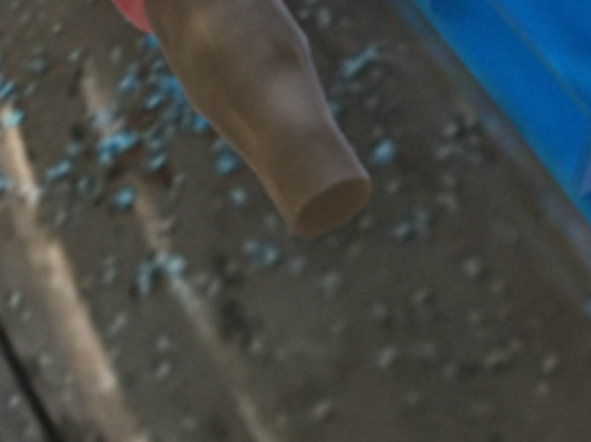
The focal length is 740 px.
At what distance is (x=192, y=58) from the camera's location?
181 mm

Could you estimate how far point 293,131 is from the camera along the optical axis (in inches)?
6.69

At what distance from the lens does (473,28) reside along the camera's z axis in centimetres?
19.0

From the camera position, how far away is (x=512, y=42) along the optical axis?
186mm

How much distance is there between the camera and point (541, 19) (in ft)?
0.465
